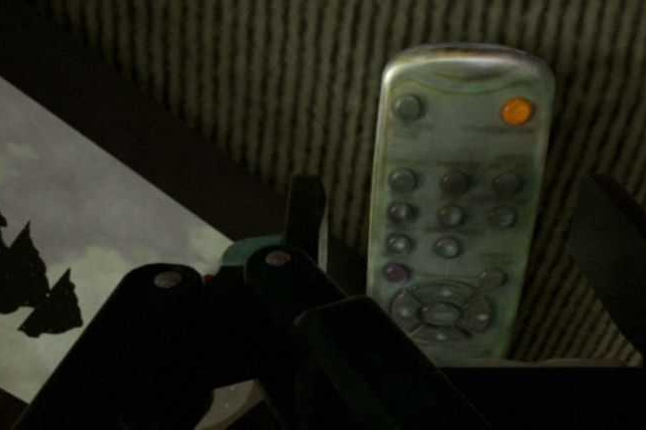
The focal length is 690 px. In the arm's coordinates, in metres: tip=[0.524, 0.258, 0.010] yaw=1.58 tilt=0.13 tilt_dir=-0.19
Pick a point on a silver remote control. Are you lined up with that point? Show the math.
Silver remote control: pixel (436, 240)
Going straight down, the gripper lands at: (439, 169)
Error right in the image ≈ 0.001 m
Error up in the image ≈ -0.022 m
Image right, in the arm's axes = (cos(yaw), sin(yaw)) = (cos(1.58), sin(1.58)) = (-0.009, 1.000)
Image up, in the arm's axes = (-sin(yaw), cos(yaw)) = (-1.000, -0.009)
Move = error right × image right + error up × image up = 0.001 × (-0.009, 1.000) + (-0.022) × (-1.000, -0.009) = (0.022, 0.001) m
Goal = tip + move = (0.524, 0.258) + (0.022, 0.001) = (0.546, 0.259) m
Distance to move = √(0.022² + 0.001²) = 0.022 m
Lined up (within 0.02 m)? 0.022 ≥ 0.02, so no
